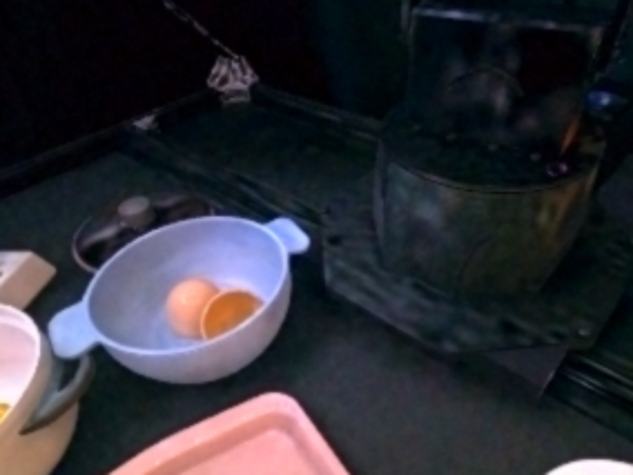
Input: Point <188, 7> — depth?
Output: 573 mm
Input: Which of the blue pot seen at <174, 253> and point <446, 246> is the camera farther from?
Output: the blue pot seen at <174, 253>
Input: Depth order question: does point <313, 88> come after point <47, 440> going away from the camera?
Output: yes
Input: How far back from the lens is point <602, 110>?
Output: 320 mm
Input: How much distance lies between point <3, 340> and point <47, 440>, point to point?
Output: 81 mm
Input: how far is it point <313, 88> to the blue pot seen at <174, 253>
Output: 349 mm
